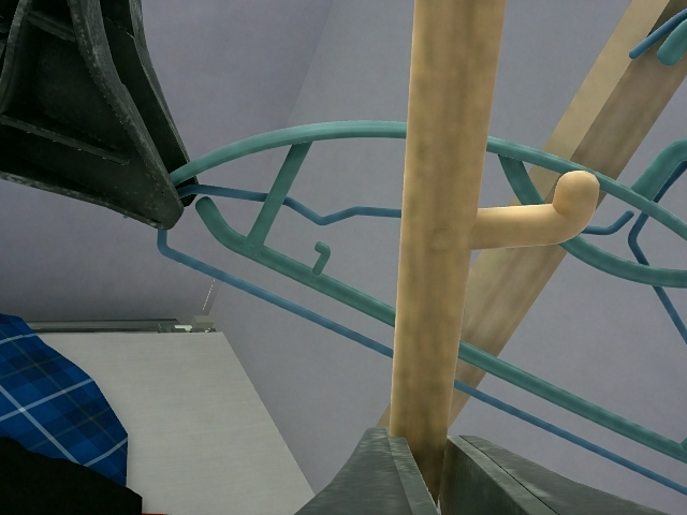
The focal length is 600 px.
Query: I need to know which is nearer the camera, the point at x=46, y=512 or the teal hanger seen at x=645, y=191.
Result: It looks like the teal hanger seen at x=645, y=191 is nearer.
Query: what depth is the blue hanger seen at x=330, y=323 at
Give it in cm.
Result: It's about 31 cm away.
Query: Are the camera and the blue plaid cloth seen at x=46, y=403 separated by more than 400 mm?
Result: yes
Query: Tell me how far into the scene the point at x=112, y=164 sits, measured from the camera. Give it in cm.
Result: I'd say 25 cm.
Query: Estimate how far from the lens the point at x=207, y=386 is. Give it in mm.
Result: Its depth is about 775 mm.
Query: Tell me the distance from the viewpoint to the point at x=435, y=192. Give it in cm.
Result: I'd estimate 7 cm.
